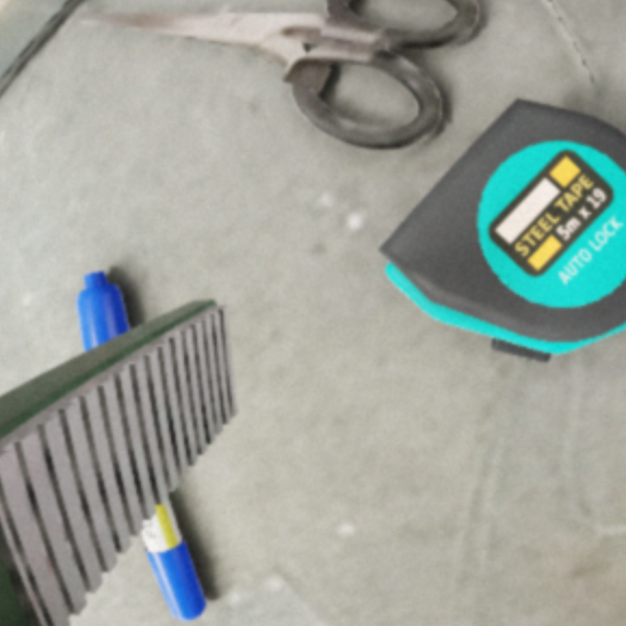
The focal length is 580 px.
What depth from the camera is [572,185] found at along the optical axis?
0.152m

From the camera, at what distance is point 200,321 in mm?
99

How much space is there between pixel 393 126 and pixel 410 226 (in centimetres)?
4.9

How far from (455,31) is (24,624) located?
0.658 ft

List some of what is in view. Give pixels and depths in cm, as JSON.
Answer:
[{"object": "scissors", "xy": [239, 31], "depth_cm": 21.1}, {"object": "tape measure", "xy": [529, 185], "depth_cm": 15.6}]

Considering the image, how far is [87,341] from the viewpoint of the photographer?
8.65 inches

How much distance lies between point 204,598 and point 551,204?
207mm

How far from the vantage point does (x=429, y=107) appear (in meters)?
0.187

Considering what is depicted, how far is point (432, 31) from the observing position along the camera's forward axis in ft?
0.608

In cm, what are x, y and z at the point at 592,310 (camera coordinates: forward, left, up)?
(15.3, -7.9, 0.2)

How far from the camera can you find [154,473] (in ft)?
0.263

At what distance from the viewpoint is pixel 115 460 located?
0.071 metres

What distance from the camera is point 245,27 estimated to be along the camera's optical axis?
8.28 inches

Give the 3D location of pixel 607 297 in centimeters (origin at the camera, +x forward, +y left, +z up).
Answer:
(15.2, -8.3, 0.6)
